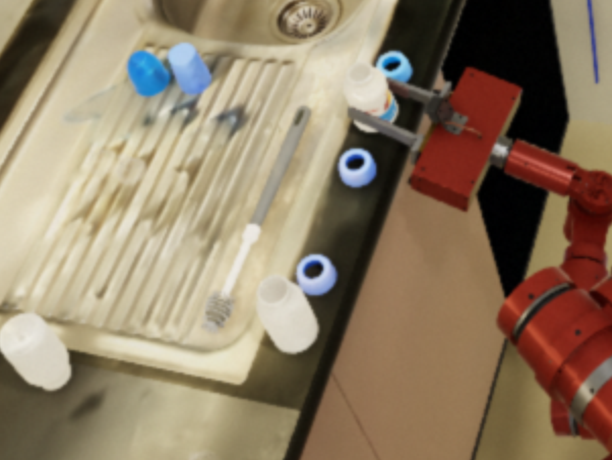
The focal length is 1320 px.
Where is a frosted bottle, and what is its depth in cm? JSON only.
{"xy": [23, 336], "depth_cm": 141.9}
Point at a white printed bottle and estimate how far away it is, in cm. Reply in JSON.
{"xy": [381, 102], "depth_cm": 158.8}
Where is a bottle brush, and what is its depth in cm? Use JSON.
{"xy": [220, 312], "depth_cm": 149.2}
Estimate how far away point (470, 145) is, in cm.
156.0
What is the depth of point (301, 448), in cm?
141.3
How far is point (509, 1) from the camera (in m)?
2.418
